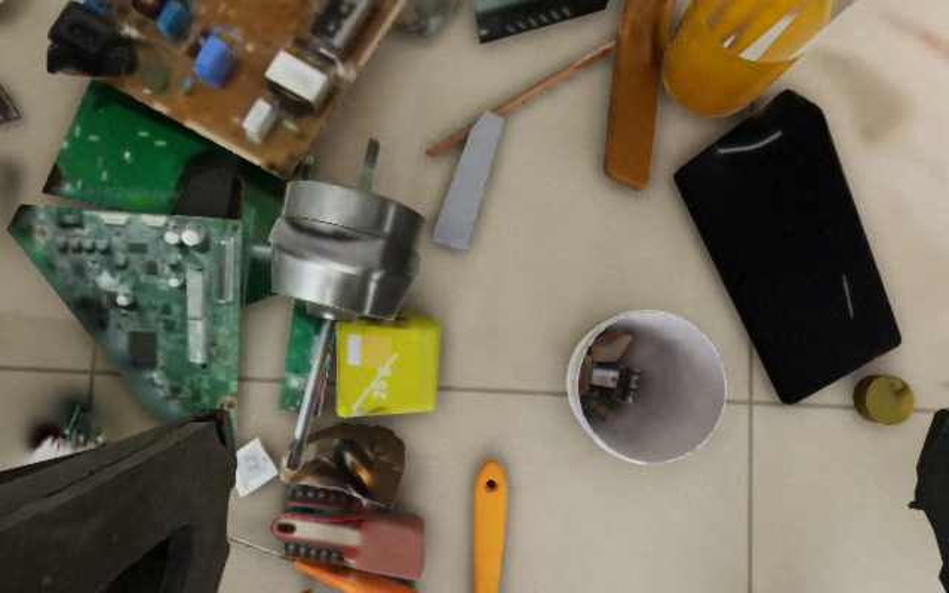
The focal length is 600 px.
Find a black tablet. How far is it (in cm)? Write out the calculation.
Position in the image: (817, 334)
Edge pixels: (738, 124), (856, 370)
Size in pixels = sqrt((856 - 738)^2 + (370 - 124)^2) = 273 px
Actual size: about 16.4 cm
Distance from the camera = focal length * actual size / size in pixels = 600 * 16.4 / 273 = 36.0 cm
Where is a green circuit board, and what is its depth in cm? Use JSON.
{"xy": [154, 298], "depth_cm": 33.7}
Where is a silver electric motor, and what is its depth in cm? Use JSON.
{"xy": [353, 237], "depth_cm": 29.3}
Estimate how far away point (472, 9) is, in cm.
38.8
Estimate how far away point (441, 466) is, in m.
0.36
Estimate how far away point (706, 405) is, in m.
0.33
